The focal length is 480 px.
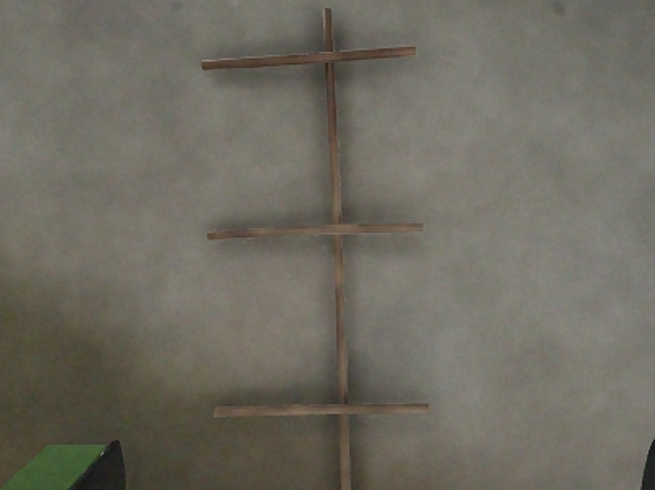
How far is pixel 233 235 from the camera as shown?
15.6cm

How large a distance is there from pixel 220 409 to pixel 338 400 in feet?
0.125

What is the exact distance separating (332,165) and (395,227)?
0.029m

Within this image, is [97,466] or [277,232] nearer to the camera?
[97,466]

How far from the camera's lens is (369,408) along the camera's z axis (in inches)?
5.85

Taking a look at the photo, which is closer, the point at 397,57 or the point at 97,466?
the point at 97,466

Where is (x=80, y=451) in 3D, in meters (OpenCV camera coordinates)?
(-0.029, 0.024, 0.058)

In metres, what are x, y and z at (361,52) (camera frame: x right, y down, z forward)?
(0.011, -0.061, 0.152)

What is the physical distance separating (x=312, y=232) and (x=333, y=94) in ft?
0.149

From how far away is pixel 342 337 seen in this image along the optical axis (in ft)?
0.505

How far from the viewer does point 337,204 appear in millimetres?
155

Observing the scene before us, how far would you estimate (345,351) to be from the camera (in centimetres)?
15.4

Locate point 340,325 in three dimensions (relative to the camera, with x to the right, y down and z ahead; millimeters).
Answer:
(4, 26, 154)

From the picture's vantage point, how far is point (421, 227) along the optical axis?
0.487ft

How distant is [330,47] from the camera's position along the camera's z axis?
0.156m

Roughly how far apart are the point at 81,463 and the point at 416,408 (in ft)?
0.361

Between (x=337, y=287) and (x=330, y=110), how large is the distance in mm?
57

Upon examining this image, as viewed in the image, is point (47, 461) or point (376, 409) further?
point (376, 409)

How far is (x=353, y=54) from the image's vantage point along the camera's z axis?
0.152 metres

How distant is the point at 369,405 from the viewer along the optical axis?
0.490 ft
